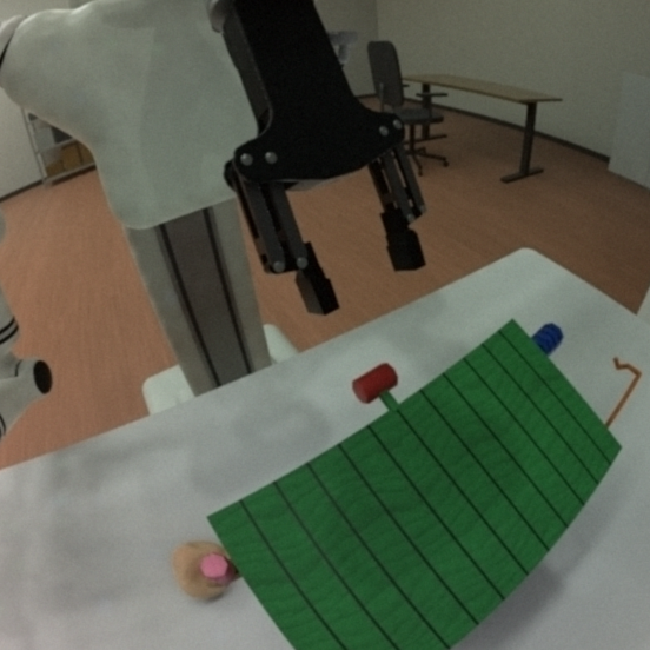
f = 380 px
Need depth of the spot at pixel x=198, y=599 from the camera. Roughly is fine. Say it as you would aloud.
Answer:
twenty-nine centimetres
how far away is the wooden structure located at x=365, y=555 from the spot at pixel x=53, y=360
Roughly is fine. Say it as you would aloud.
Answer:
one hundred ninety-eight centimetres
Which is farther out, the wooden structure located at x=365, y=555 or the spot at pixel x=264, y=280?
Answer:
the spot at pixel x=264, y=280
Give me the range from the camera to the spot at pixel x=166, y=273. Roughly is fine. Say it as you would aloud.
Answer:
sixty-one centimetres
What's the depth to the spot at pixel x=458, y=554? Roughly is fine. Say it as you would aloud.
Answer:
fifteen centimetres
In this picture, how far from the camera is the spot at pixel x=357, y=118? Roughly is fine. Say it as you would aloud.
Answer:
sixteen centimetres
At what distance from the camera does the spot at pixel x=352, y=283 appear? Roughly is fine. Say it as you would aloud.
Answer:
one hundred eighty-nine centimetres
